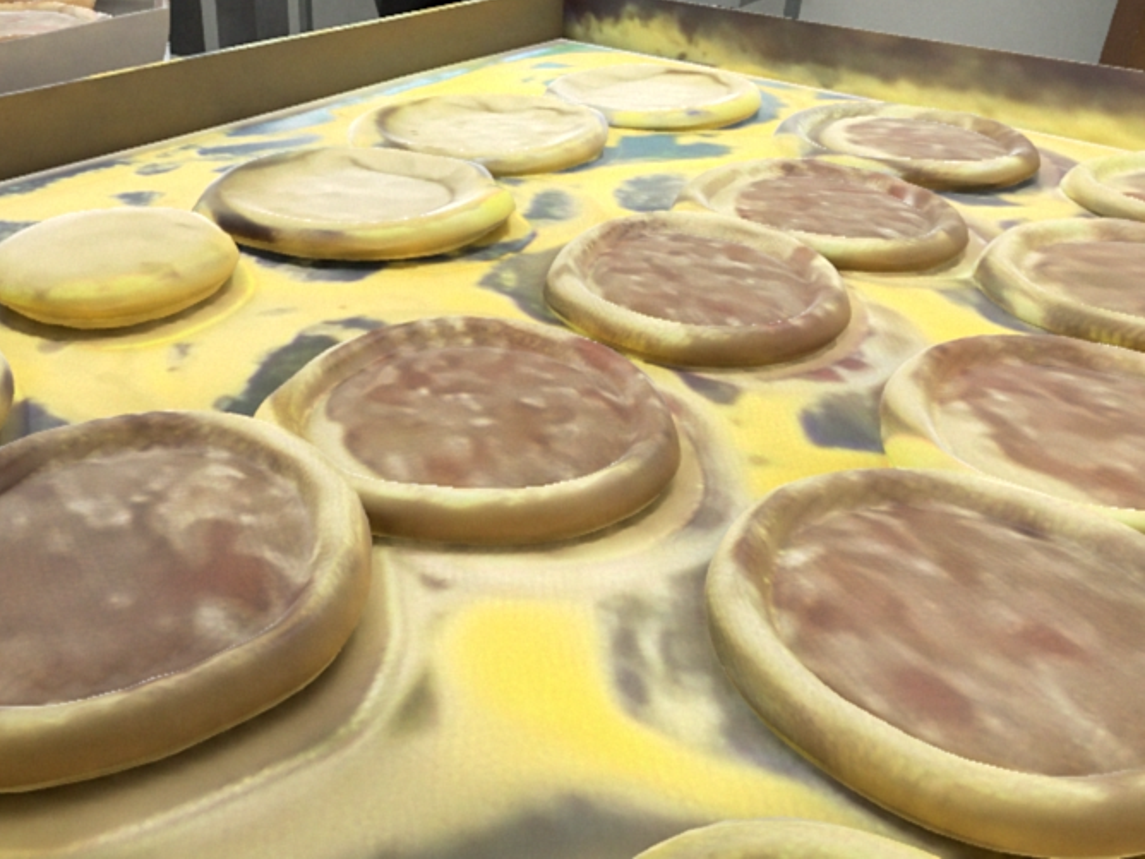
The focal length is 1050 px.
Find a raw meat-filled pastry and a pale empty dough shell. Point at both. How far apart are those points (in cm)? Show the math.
Raw meat-filled pastry: pixel (866, 215), depth: about 38.6 cm
Pale empty dough shell: pixel (381, 203), depth: about 39.1 cm
Difference in the image plane: about 17.9 cm
Depth difference = 39.1 - 38.6 = 0.5 cm
Straight-line distance = sqrt(difference in the image plane^2 + depth difference^2) = sqrt(17.9^2 + 0.5^2) = 17.9 cm
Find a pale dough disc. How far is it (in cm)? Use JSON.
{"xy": [175, 251], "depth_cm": 32.4}
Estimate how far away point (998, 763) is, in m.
0.17
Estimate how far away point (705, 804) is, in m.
0.17
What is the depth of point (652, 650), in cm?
19.5
